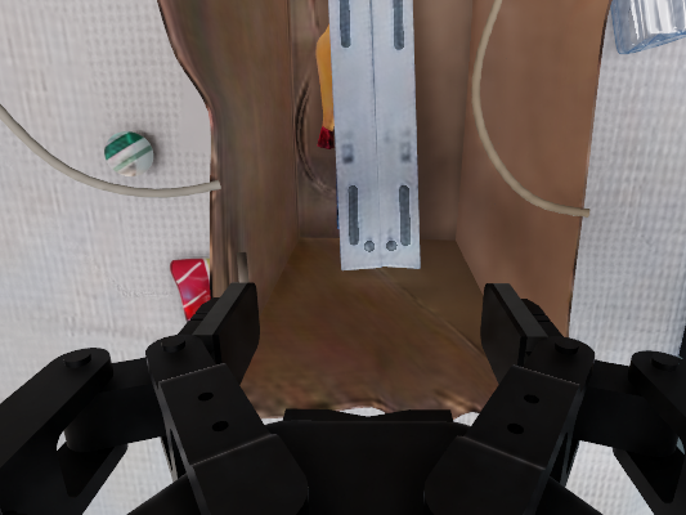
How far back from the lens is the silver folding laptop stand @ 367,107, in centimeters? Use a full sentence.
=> From the viewpoint of this photo, the silver folding laptop stand @ 367,107 is 35.2 cm away.
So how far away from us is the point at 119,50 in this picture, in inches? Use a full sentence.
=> From the lens, the point at 119,50 is about 16.2 in away.
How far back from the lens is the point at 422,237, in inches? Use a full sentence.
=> The distance from the camera to the point at 422,237 is 17.6 in.
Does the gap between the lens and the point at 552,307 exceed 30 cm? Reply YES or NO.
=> NO
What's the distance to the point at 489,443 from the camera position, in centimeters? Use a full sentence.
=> The point at 489,443 appears at a camera distance of 6.9 cm.
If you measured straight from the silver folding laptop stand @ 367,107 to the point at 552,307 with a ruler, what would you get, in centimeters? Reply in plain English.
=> Straight-line distance, the silver folding laptop stand @ 367,107 to the point at 552,307: 21.4 cm.
